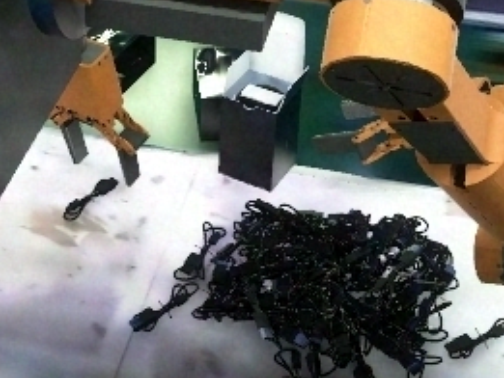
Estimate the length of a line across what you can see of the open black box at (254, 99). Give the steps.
Real span ≈ 9.4 cm
Endpoints: (222, 95), (300, 105)
Apparent span = √((300 − 222)² + (105 − 95)²) = 79 px
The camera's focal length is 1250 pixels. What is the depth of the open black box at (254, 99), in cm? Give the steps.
Distance from the camera = focal length × real span ÷ apparent span = 1250 × 9.4 ÷ 79 = 148.7 cm
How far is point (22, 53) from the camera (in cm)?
80.3
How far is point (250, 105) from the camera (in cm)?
146.1
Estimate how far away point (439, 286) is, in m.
1.306
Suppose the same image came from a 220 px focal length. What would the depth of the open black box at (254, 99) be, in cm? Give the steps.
Distance from the camera = focal length × real span ÷ apparent span = 220 × 9.4 ÷ 79 = 26.2 cm
